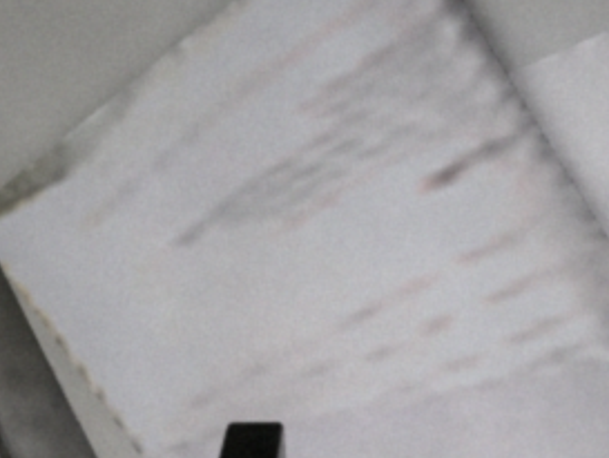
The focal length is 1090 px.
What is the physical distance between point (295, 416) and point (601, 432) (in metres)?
0.10

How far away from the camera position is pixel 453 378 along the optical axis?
0.30 m

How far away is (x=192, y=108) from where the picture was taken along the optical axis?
31.6 cm

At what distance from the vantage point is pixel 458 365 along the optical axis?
0.29 m

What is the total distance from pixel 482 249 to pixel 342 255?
0.04 m

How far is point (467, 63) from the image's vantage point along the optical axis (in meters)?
0.26

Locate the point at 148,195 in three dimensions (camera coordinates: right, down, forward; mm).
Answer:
(-47, -10, 337)

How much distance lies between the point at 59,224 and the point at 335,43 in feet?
0.42

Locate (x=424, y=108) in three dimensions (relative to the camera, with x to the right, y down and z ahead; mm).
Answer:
(30, -30, 274)

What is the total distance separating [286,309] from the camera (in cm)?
32.1

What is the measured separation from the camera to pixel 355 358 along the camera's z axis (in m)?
0.31

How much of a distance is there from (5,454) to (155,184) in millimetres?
124

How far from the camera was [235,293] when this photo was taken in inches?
13.01

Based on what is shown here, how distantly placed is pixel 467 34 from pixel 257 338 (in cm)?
11.9

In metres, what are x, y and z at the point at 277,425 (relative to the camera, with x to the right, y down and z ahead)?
(-0.003, 0.024, 0.135)

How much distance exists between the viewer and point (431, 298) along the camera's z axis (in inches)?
11.48

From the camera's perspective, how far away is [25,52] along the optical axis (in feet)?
1.14
